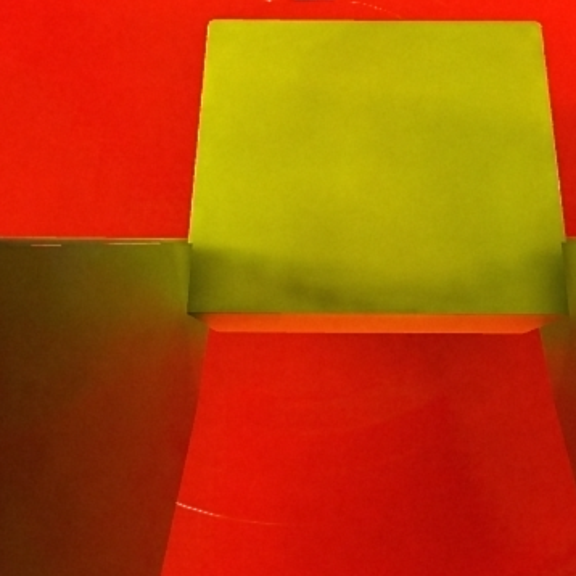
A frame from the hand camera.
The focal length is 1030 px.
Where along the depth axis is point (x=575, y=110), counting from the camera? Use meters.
0.179 meters from the camera.
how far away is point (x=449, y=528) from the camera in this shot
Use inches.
6.5 inches, roughly.
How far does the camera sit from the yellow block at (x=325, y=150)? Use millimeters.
The camera is 114 millimeters from the yellow block at (x=325, y=150).
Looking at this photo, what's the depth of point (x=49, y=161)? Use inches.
It's roughly 7.1 inches from the lens.
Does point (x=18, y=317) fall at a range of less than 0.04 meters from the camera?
no
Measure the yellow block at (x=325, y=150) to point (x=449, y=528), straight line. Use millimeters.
Somewhere around 78 millimeters.
